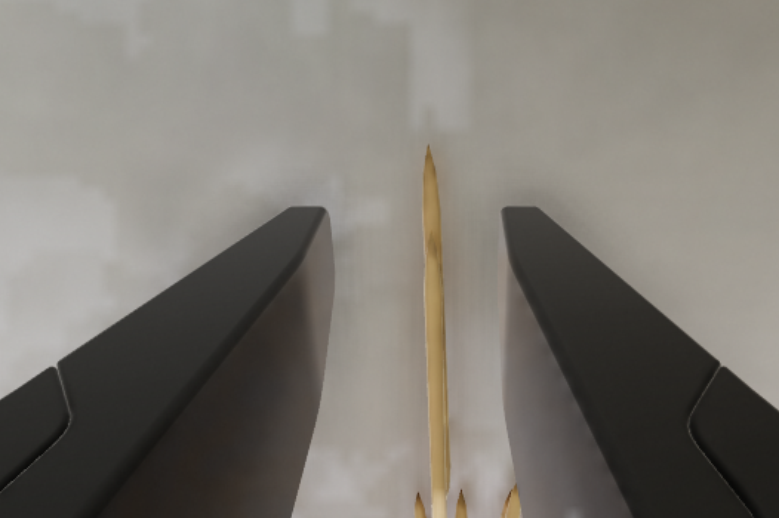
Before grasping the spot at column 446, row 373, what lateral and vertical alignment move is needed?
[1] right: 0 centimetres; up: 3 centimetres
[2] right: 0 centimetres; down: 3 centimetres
2
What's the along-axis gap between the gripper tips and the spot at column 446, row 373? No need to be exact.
1 centimetre.
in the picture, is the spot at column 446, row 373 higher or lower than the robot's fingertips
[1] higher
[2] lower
2
